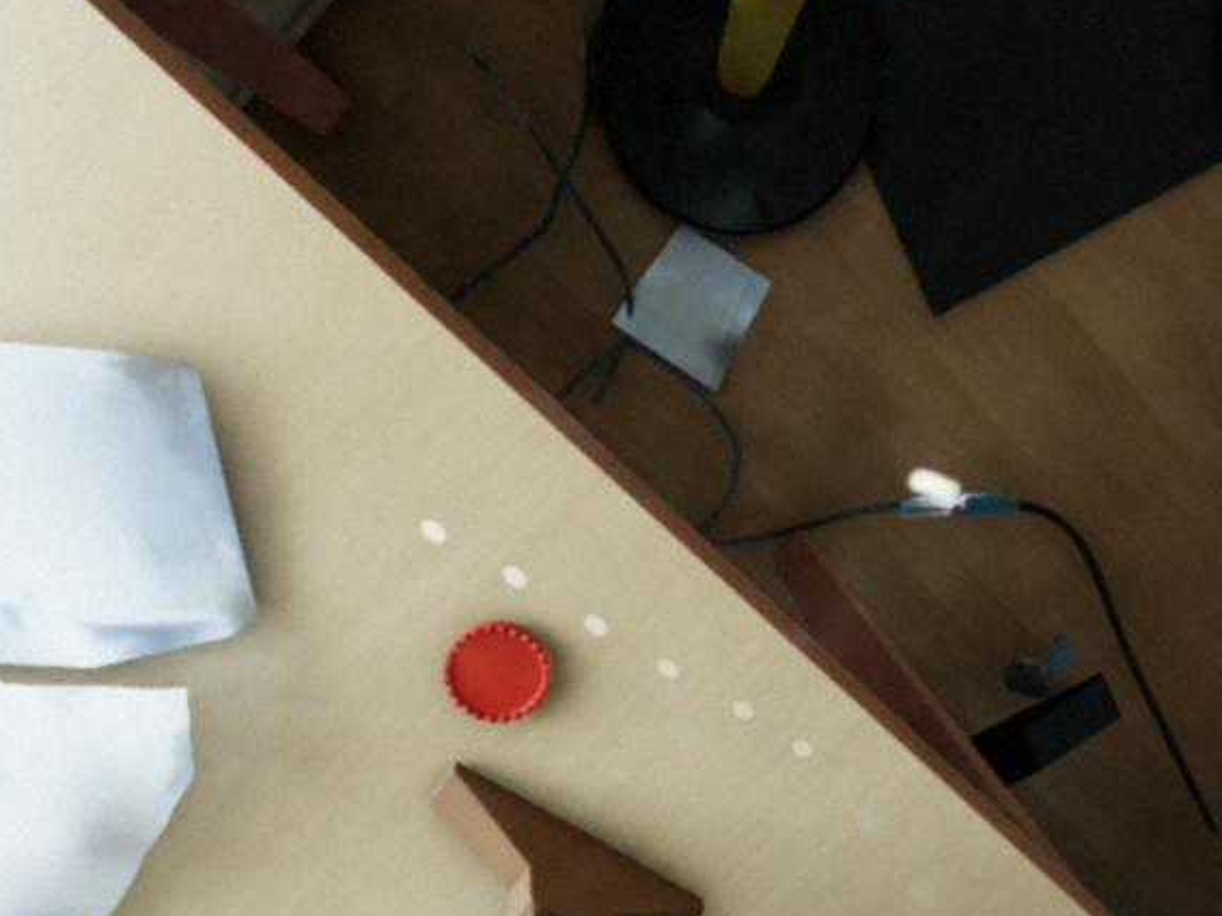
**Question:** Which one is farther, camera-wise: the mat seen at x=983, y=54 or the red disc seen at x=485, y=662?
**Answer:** the mat

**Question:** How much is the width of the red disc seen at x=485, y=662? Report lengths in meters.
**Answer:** 0.033 m

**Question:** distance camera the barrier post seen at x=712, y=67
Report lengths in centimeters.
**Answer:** 80.0 cm

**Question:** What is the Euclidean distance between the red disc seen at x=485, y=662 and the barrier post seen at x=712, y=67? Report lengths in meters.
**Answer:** 0.800 m

